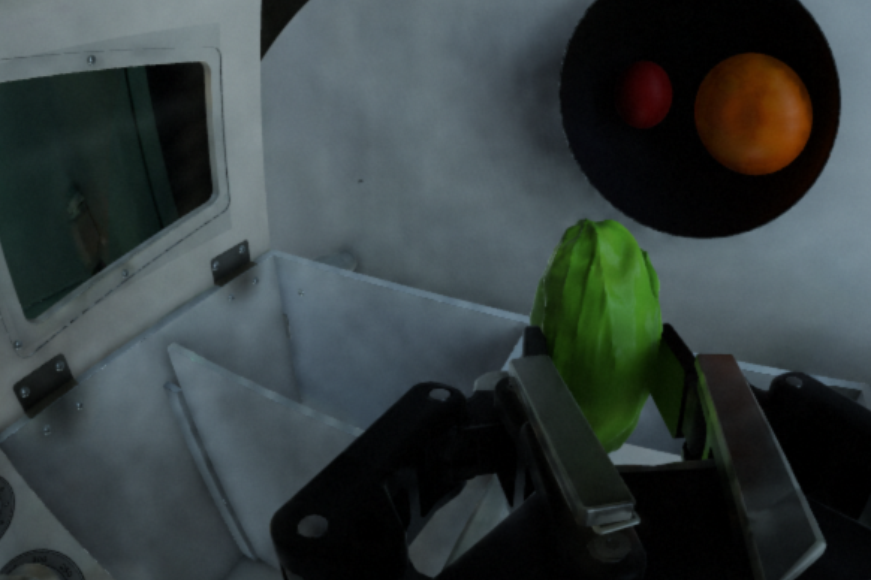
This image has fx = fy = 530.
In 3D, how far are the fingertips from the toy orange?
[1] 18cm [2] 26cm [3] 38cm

1

